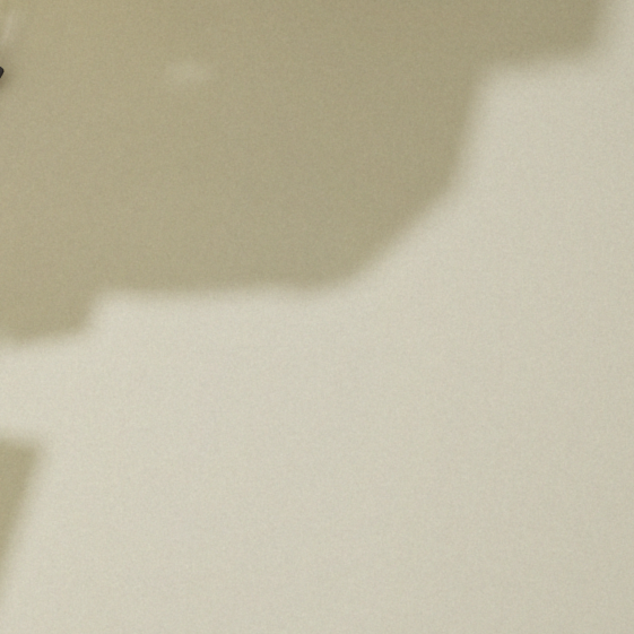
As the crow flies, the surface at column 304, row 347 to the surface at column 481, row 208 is 7.3 cm.
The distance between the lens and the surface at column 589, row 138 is 34.2 cm.
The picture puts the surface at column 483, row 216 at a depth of 33.0 cm.
